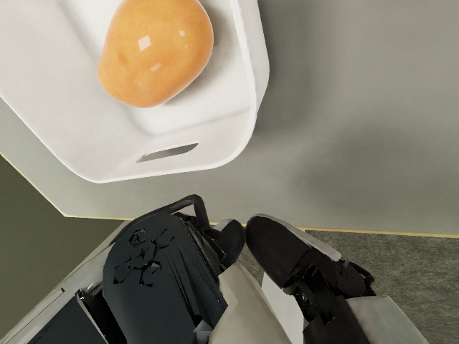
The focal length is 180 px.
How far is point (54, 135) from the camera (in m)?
0.165
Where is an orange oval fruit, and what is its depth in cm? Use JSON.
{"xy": [138, 59], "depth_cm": 12.1}
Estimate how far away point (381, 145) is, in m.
0.152
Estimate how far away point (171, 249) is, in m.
0.029
